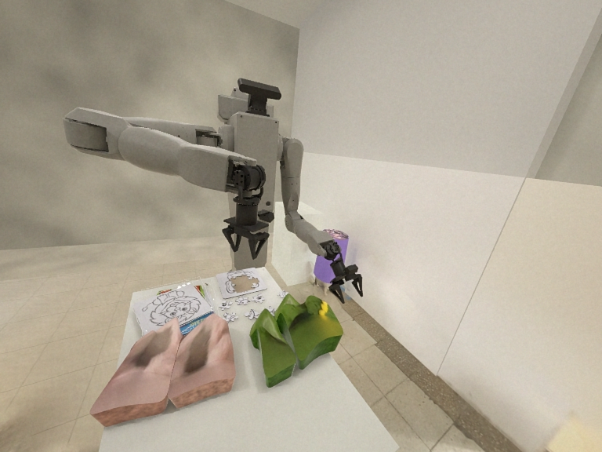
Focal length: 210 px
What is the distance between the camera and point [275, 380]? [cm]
37.9 centimeters.
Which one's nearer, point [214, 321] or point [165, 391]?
Point [165, 391].
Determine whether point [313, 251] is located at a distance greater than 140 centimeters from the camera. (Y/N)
N.
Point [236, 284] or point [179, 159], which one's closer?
Point [179, 159].
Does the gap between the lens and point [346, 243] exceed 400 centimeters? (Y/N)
N.
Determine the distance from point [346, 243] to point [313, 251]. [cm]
103.6 centimeters.
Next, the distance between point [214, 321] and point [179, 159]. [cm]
37.9 centimeters.
